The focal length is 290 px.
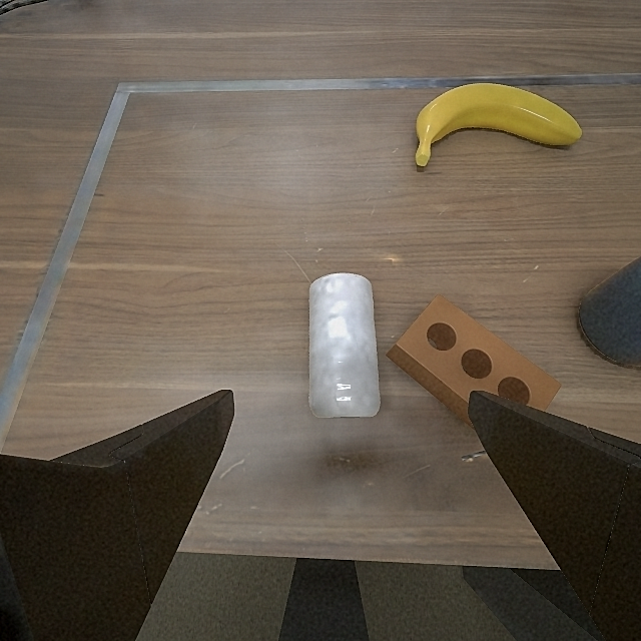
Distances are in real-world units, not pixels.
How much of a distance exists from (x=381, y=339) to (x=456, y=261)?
10.3cm

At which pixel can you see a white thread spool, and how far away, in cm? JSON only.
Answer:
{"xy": [331, 328], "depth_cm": 19.8}

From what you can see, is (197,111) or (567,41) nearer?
(197,111)

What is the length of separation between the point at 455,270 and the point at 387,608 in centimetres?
112.0

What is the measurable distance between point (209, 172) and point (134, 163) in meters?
0.084

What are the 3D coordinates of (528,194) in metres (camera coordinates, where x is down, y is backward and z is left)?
(-0.124, -0.288, -0.206)

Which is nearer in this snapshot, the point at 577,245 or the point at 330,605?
the point at 577,245

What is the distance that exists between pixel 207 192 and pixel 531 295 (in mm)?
321

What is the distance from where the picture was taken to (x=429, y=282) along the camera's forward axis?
260mm

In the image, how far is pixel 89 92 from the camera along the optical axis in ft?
1.152

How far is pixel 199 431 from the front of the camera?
0.083m

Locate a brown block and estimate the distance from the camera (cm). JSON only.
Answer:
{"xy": [441, 314], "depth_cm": 20.9}

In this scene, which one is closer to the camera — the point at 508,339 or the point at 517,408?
the point at 517,408

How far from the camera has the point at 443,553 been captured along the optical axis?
196 mm

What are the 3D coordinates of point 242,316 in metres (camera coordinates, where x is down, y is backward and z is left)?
(-0.003, -0.254, 0.068)

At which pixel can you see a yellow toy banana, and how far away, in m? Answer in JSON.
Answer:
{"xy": [499, 101], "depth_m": 0.289}

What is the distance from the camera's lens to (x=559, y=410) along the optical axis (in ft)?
0.732

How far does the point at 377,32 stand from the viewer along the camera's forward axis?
37.5 centimetres

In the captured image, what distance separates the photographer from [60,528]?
0.045 m

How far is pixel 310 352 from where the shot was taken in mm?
207
